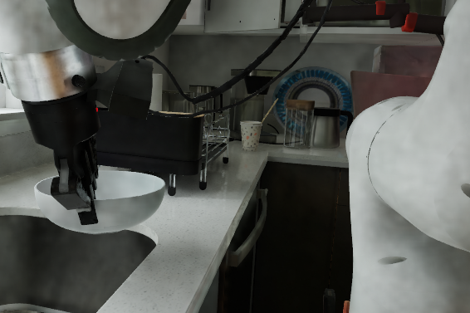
closest between the white bowl and the glass jar ... The white bowl
closer to camera (the black dish drying rack located at (144, 164) vs the paper cup located at (251, 141)) ... The black dish drying rack
the glass jar estimated length ... 21 centimeters
gripper opening for the glass jar ... 11 centimeters
